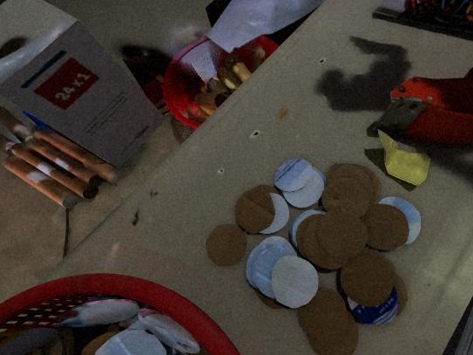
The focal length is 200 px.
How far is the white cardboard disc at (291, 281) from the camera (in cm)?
21.3
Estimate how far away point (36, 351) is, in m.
0.172
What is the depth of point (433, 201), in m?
0.252
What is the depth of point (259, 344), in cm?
22.1
